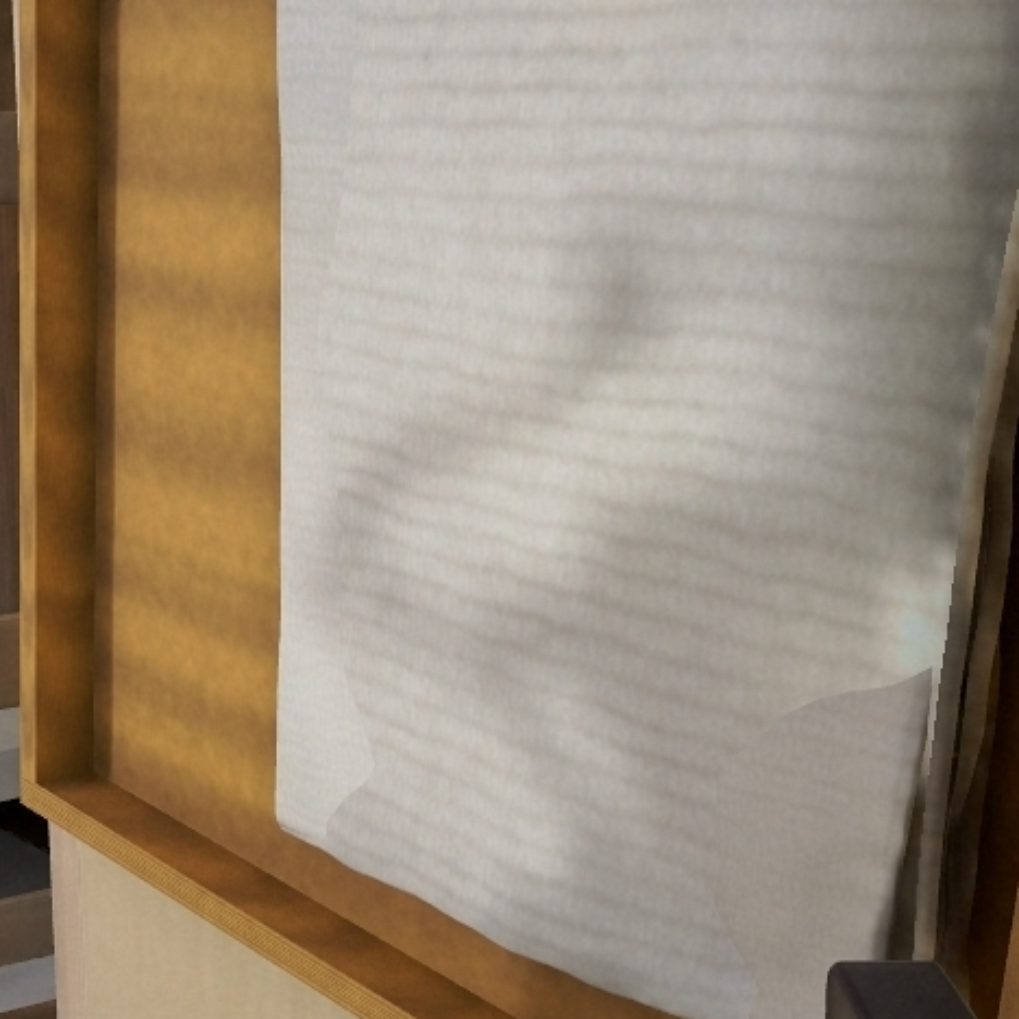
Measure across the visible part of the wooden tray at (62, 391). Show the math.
Physical span ~ 1.9 cm
Opposite edges: (20, 391), (95, 391)
Span in pixels = 95 - 20 = 75 px
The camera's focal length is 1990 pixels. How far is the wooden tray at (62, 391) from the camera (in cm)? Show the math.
Depth = focal length * physical span / span in pixels = 1990 * 1.9 / 75 = 50.4 cm
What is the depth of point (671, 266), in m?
0.329
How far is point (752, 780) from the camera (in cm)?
33.1
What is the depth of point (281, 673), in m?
0.438
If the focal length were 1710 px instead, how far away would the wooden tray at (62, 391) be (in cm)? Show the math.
Depth = focal length * physical span / span in pixels = 1710 * 1.9 / 75 = 43.3 cm
